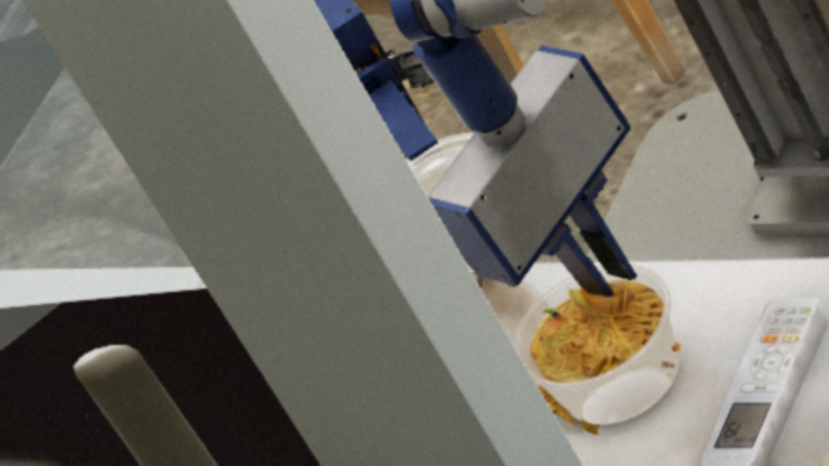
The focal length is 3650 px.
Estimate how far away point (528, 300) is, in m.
2.823
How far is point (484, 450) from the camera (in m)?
1.913
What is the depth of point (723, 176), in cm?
359.5
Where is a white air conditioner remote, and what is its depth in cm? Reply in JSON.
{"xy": [776, 334], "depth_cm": 267.8}
